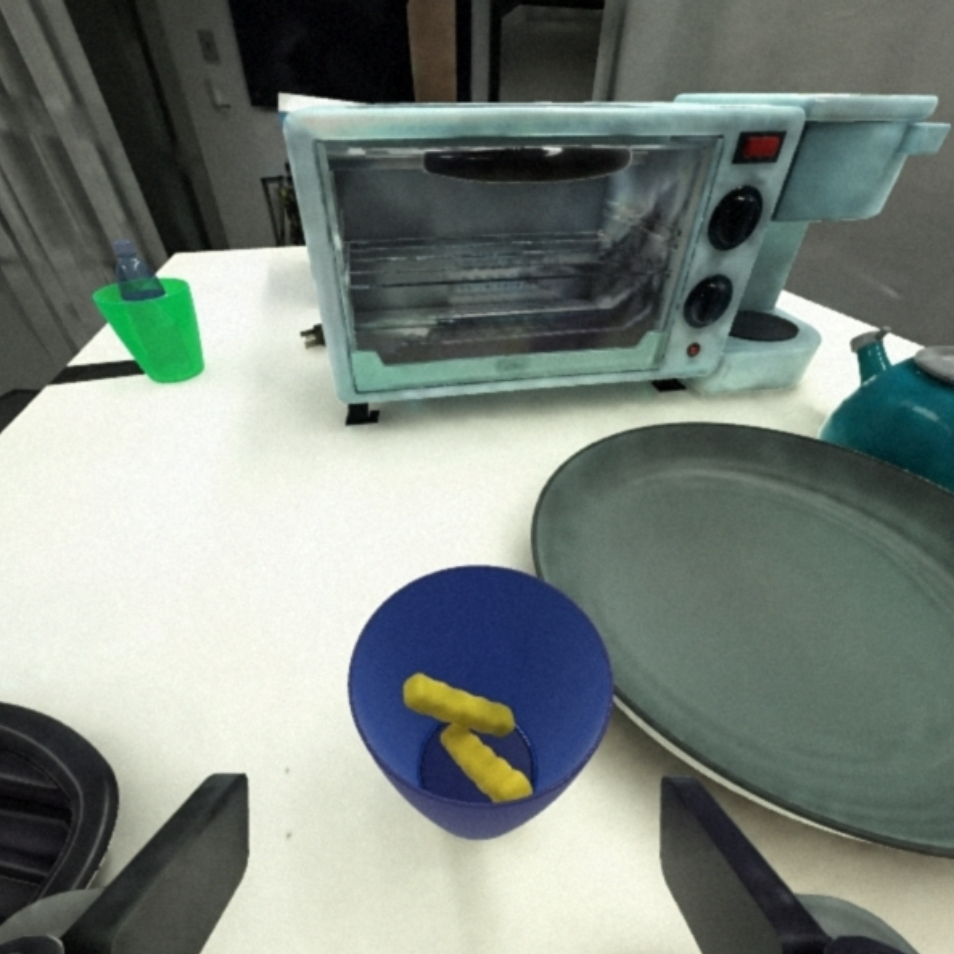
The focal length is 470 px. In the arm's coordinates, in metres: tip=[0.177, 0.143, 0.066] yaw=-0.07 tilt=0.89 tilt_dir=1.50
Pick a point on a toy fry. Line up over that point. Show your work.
Toy fry: at (467, 747)
Where the gripper would land: (455, 818)
Offset right in the image ≈ 0.003 m
Offset up in the image ≈ 0.032 m
Image right, in the arm's axes = (cos(yaw), sin(yaw)) = (cos(-0.07), sin(-0.07)) = (0.998, -0.070)
Image up, in the arm's axes = (-sin(yaw), cos(yaw)) = (0.070, 0.998)
Move = offset right · image right + offset up · image up = 0.003 · (0.998, -0.070) + 0.032 · (0.070, 0.998) = (0.005, 0.032) m
New position = tip + move = (0.177, 0.143) + (0.005, 0.032) = (0.182, 0.175) m
Distance to move = √(0.005² + 0.032²) = 0.032 m
Already lined up (within 0.02 m)? 0.032 ≥ 0.02, so no
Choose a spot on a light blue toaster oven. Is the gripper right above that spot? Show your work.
Light blue toaster oven: at (736, 185)
Where the gripper would land: (455, 818)
Offset right in the image ≈ 0.185 m
Offset up in the image ≈ 0.338 m
Image right, in the arm's axes = (cos(yaw), sin(yaw)) = (cos(-0.07), sin(-0.07)) = (0.998, -0.070)
Image up, in the arm's axes = (-sin(yaw), cos(yaw)) = (0.070, 0.998)
Move = offset right · image right + offset up · image up = 0.185 · (0.998, -0.070) + 0.338 · (0.070, 0.998) = (0.208, 0.324) m
New position = tip + move = (0.177, 0.143) + (0.208, 0.324) = (0.385, 0.467) m
Distance to move = √(0.208² + 0.324²) = 0.385 m
Lined up (within 0.02 m)? 0.385 ≥ 0.02, so no
